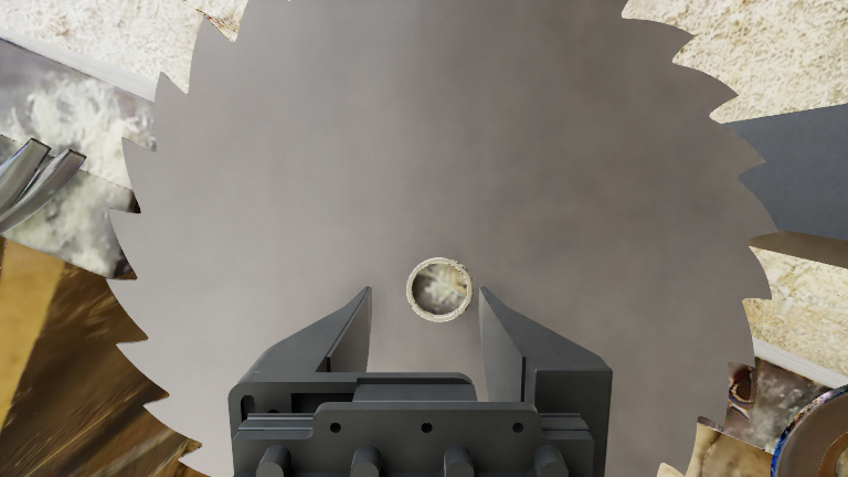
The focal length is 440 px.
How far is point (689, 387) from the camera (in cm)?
21.0
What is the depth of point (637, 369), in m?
0.21
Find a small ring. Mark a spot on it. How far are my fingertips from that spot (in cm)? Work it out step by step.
Where the fingertips would meet: at (425, 300), depth ≈ 19.2 cm
Small ring: at (426, 263), depth ≈ 20.1 cm
Ahead = object depth − fingertip depth = 20.1 − 19.2 = 0.9 cm
Right of the fingertips ≈ 0.1 cm
Down from the fingertips ≈ -1.5 cm
Total distance = √(ahead² + right² + down²) = √(0.9² + 0.1² + (-1.5)²) = 1.8 cm
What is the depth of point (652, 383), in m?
0.21
